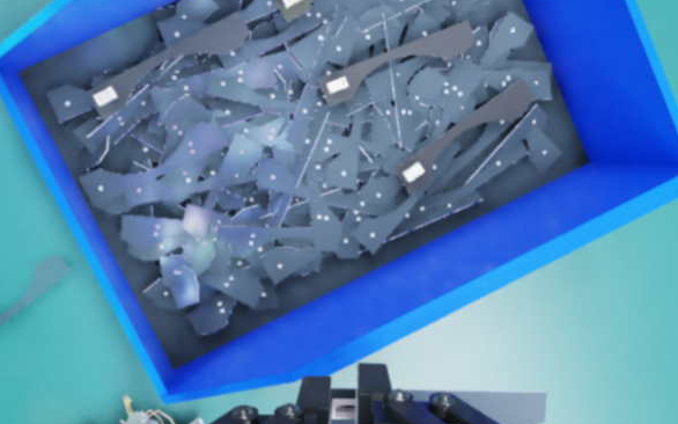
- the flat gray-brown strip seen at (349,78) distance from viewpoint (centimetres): 27.4
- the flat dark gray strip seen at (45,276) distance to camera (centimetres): 30.2
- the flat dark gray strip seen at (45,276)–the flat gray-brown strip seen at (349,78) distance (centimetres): 13.8
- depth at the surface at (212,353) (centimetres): 28.4
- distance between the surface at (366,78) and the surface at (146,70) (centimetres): 7.5
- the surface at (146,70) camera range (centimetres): 26.5
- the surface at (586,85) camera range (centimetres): 27.5
